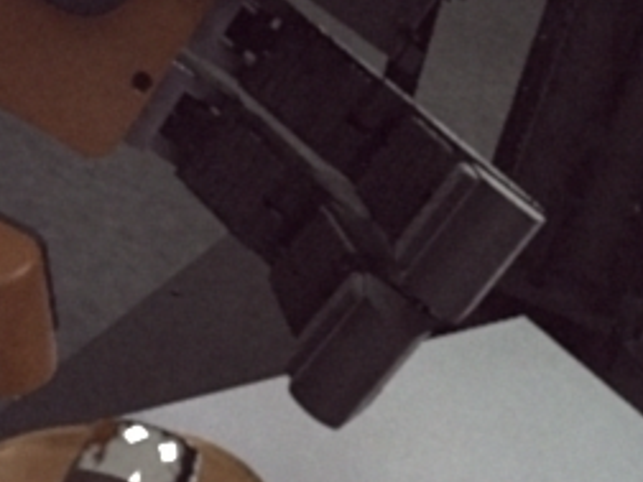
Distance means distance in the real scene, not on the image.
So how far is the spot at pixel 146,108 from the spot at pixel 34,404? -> I'd say 42.8 cm.
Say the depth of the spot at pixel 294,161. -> 25.3 cm or so.
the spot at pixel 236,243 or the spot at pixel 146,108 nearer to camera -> I'd say the spot at pixel 146,108.
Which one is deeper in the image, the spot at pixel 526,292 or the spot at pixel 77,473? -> Probably the spot at pixel 526,292.
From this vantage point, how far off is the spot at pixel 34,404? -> 64.1 cm or so.
